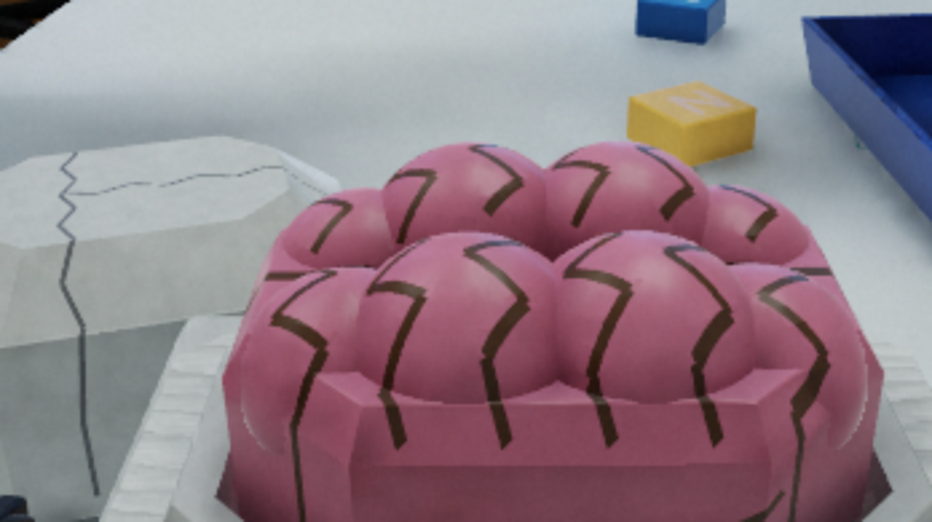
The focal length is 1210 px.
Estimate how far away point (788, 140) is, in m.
0.398
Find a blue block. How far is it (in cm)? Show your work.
Location: (697, 14)
Edges: (637, 8), (725, 19)
Apparent size = sqrt((725 - 637)^2 + (19 - 8)^2) = 89 px
Real size ≈ 3.7 cm
Distance from the camera = focal length * real size / apparent size = 1210 * 3.7 / 89 = 50.3 cm
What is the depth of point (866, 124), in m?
0.385
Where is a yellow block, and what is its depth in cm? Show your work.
Location: (694, 108)
Edges: (627, 123), (755, 123)
Apparent size = 755 - 627 = 128 px
Real size ≈ 4.1 cm
Distance from the camera = focal length * real size / apparent size = 1210 * 4.1 / 128 = 38.8 cm
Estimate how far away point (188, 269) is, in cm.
23.1
